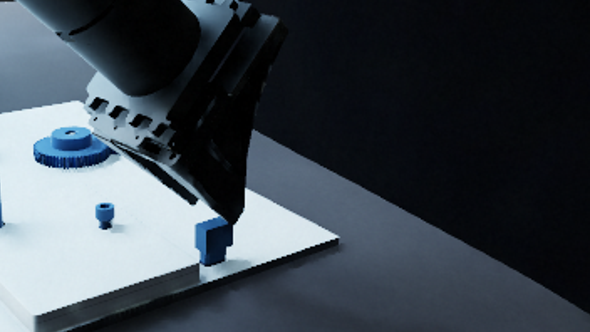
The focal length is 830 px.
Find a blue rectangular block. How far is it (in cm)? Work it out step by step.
Location: (215, 245)
Endpoints: (213, 218), (213, 264)
Apparent span = 264 - 218 = 46 px
Physical span: about 2.9 cm
Distance from the camera = focal length * physical span / apparent span = 830 * 2.9 / 46 = 52.3 cm
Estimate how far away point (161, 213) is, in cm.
58.7
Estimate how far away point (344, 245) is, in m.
0.561
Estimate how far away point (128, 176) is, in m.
0.652
